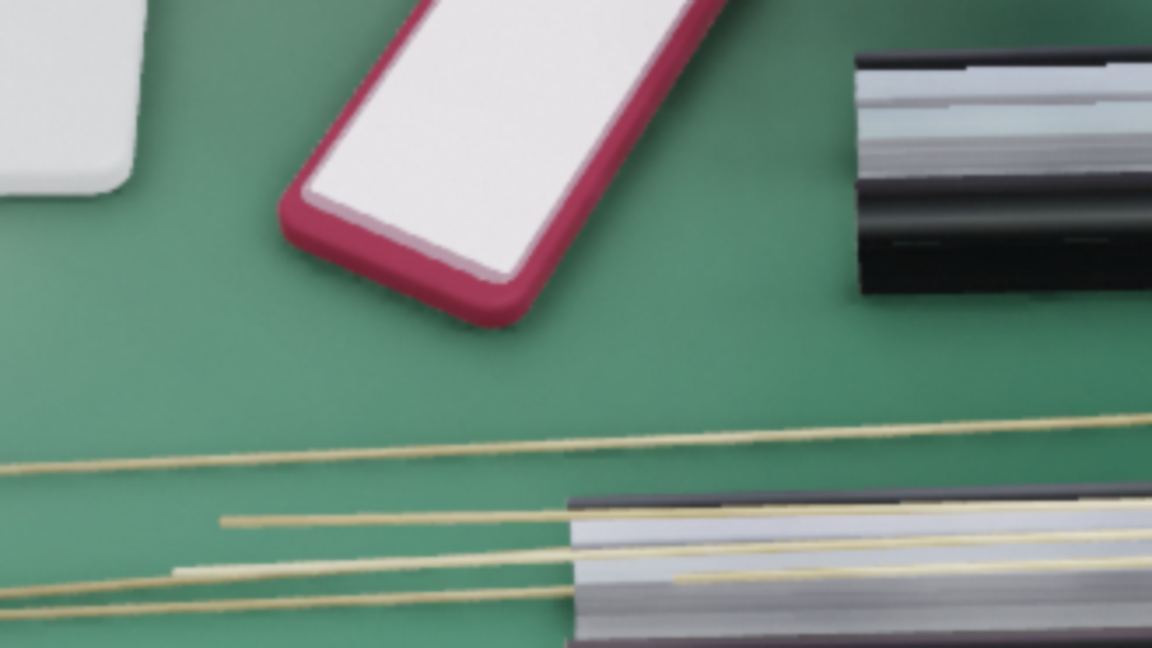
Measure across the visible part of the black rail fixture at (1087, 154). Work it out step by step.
Physical span ≈ 7.0 cm
Endpoints: (1085, 46), (1090, 290)
Apparent span = sqrt((1090 - 1085)^2 + (290 - 46)^2) = 244 px
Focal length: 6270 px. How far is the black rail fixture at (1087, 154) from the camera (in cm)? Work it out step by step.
Depth = focal length * physical span / apparent span = 6270 * 7.0 / 244 = 179.9 cm
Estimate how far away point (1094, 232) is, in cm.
175.3
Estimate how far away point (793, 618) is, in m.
1.702
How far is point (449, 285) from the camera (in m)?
1.791
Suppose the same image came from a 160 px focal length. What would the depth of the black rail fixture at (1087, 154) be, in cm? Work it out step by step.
Depth = focal length * physical span / apparent span = 160 * 7.0 / 244 = 4.6 cm
